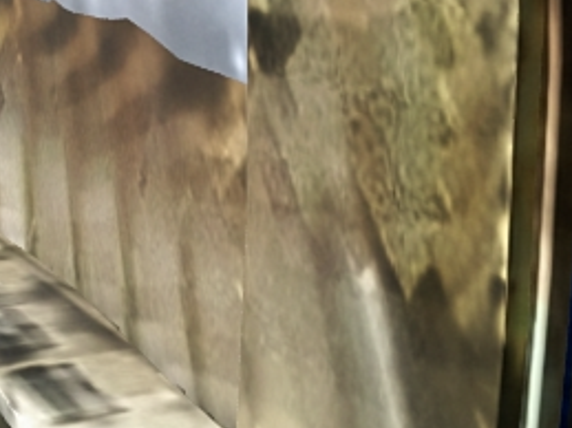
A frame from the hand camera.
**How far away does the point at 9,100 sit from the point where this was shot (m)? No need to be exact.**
0.28 m

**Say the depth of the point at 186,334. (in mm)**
209 mm

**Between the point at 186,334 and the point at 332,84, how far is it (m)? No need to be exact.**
0.06 m

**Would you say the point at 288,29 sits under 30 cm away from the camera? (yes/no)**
yes

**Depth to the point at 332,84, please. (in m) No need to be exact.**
0.16 m

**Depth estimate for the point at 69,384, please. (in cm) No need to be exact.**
21 cm

